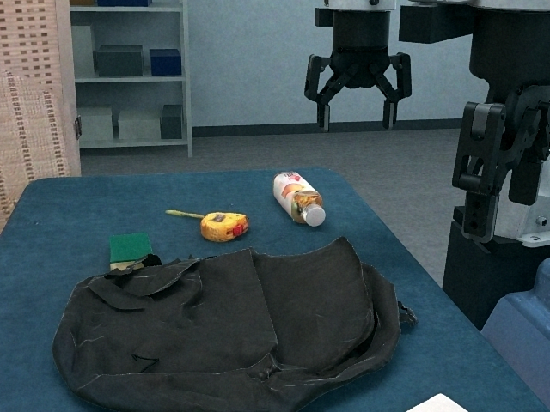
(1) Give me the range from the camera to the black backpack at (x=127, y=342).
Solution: approximately 29.7 inches
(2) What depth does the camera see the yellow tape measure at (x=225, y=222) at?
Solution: approximately 42.2 inches
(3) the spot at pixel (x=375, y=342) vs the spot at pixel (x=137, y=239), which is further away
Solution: the spot at pixel (x=137, y=239)
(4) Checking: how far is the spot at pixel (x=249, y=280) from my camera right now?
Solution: approximately 34.3 inches
